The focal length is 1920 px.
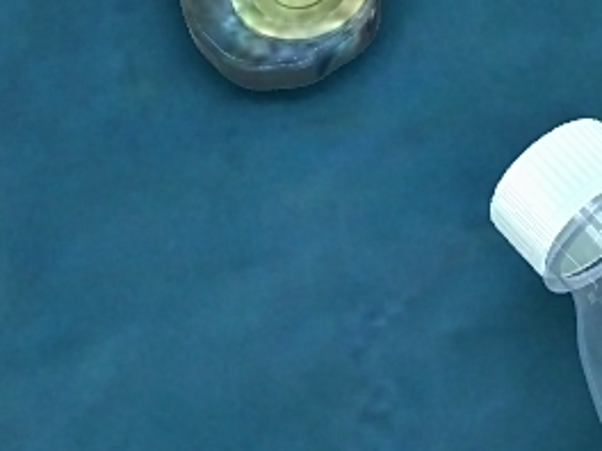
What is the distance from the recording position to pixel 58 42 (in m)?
0.474

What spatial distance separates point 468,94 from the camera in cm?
44.9

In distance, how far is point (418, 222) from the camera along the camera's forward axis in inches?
17.17

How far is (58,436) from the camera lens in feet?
1.398

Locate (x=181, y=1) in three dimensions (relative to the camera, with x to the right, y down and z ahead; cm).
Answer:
(-2.9, -5.4, 46.1)

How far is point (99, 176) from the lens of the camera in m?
0.455

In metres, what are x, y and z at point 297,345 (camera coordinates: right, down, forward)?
(-0.001, 0.027, 0.427)

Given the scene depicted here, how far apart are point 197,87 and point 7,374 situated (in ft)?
0.274

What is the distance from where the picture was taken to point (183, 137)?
1.496 ft

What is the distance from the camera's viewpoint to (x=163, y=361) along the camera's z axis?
16.95 inches

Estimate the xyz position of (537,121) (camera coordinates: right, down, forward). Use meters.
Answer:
(0.054, -0.024, 0.443)

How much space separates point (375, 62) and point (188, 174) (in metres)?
0.052

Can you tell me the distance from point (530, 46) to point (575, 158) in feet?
0.245

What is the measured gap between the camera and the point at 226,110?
0.458 m

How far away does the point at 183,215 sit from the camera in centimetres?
44.7
